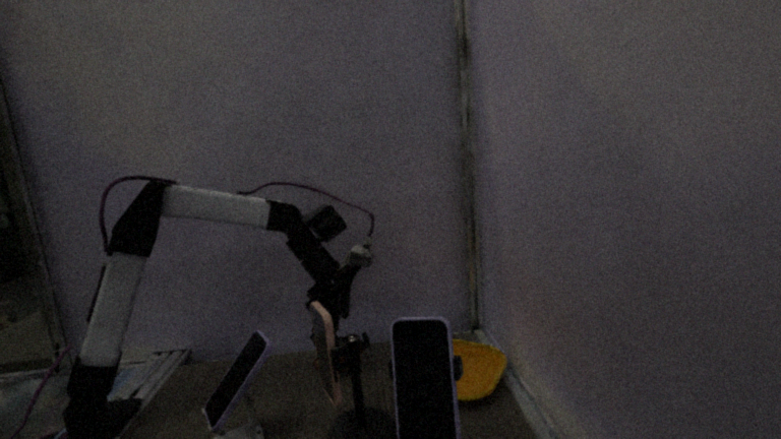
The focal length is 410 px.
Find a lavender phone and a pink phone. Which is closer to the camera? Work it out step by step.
Lavender phone: pixel (427, 350), depth: about 48.4 cm
Pink phone: pixel (323, 330), depth: about 59.7 cm
Comparison: 48.4 < 59.7
Answer: lavender phone
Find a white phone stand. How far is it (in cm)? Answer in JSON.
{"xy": [252, 424], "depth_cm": 67.7}
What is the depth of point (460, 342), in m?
0.909
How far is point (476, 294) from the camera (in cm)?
104.0
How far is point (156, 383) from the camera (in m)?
0.893
